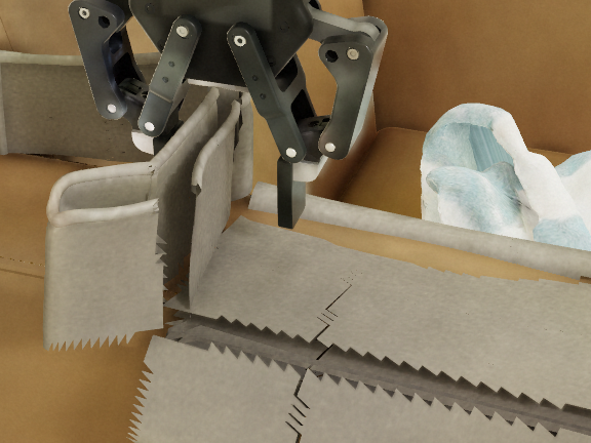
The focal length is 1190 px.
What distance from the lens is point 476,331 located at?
1.750 feet

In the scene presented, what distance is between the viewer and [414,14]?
1.167 m

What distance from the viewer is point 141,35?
75.2 centimetres

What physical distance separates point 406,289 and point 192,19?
0.536 ft

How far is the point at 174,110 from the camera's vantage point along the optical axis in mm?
557

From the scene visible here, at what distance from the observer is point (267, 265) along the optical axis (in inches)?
22.51

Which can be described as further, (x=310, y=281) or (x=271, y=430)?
(x=310, y=281)

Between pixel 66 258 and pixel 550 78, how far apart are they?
2.521 ft

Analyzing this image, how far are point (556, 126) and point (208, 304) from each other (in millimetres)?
723

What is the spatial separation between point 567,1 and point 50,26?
1.951 feet

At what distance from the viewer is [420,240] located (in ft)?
1.984

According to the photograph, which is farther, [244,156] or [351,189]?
[351,189]

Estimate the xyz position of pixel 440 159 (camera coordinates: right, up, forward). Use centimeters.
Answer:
(10.6, 4.5, 86.7)

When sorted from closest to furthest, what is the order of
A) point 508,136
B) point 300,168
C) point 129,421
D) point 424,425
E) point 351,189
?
point 424,425 → point 300,168 → point 129,421 → point 508,136 → point 351,189

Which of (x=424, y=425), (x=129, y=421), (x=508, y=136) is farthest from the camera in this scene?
(x=508, y=136)

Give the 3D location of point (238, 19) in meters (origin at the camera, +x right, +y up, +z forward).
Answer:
(-0.024, 0.085, 0.501)

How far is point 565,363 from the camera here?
20.33 inches

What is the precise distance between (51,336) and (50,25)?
23.1 centimetres

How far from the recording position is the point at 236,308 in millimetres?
537

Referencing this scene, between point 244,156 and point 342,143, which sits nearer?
point 342,143

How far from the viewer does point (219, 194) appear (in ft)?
1.886

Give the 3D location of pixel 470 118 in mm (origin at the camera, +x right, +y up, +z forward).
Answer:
(124, 73, 845)

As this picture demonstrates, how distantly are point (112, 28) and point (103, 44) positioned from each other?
0.011 m
